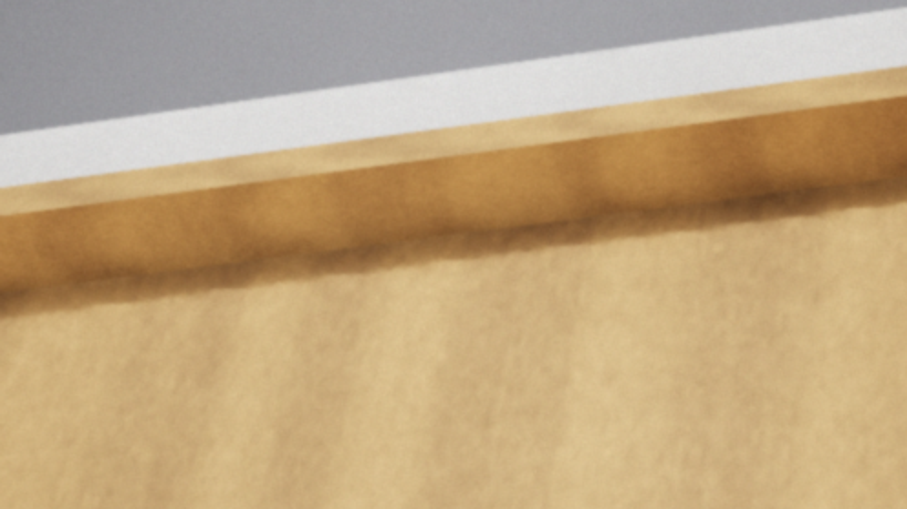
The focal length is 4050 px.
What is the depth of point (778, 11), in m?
2.048
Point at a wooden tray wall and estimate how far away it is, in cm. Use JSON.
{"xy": [473, 186], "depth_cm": 69.0}
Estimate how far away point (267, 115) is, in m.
0.750
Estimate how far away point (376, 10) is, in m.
2.128
